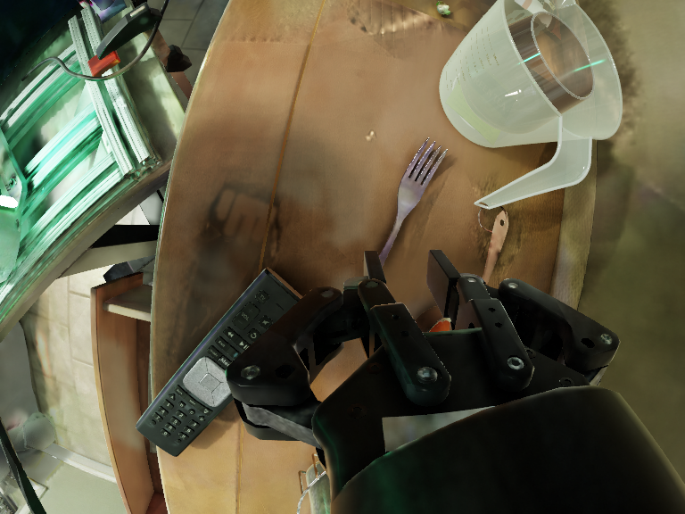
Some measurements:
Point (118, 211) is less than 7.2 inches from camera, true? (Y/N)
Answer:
N
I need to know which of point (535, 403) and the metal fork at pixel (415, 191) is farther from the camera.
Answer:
That's the metal fork at pixel (415, 191).
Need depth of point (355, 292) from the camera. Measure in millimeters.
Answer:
The camera is 130 millimeters from point (355, 292).
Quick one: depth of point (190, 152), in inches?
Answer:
Somewhere near 8.2 inches.
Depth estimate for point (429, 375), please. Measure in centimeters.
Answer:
I'd estimate 7.0 centimeters.
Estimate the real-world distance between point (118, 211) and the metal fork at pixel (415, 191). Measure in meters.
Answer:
That's roughly 0.372 meters.
